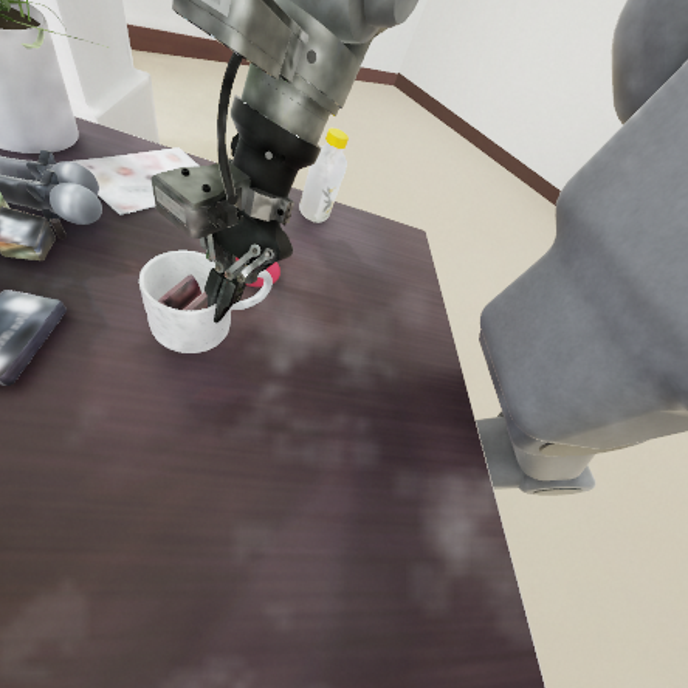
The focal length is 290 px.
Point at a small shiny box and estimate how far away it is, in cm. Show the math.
Position in the image: (30, 239)
Opposite edges: (18, 258), (30, 213)
Size in the image = √((30 - 18)² + (258 - 213)²) = 47 px
Real size ≈ 6.1 cm
Depth = focal length · real size / size in the image = 290 · 6.1 / 47 = 37.6 cm
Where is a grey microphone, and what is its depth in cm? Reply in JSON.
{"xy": [51, 205], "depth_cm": 39.4}
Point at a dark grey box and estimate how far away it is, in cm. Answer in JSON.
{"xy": [25, 326], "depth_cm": 32.2}
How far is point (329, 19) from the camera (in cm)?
17.5
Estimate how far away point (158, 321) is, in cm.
30.4
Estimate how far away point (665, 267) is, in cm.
22.5
